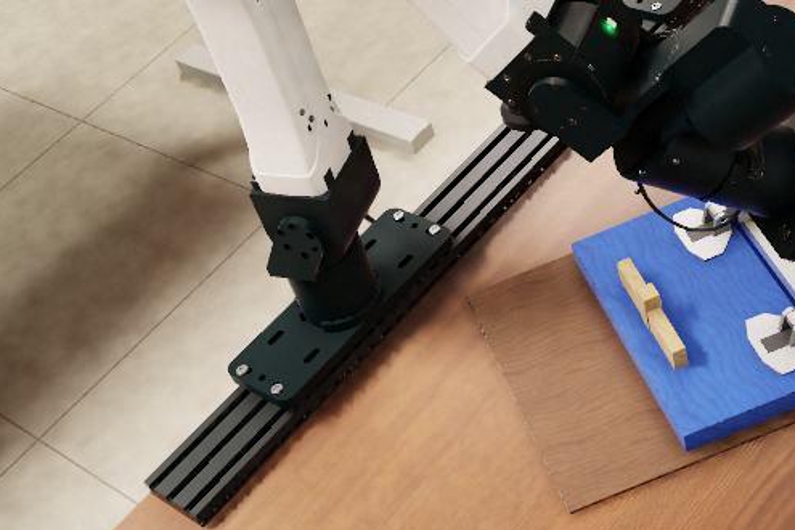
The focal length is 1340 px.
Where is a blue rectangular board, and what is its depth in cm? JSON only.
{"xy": [643, 283], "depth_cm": 95.2}
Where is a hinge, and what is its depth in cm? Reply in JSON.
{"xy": [781, 344], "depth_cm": 90.6}
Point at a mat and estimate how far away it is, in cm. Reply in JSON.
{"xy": [567, 416], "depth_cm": 93.8}
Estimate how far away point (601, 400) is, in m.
0.940
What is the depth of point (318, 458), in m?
0.976
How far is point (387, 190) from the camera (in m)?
2.342
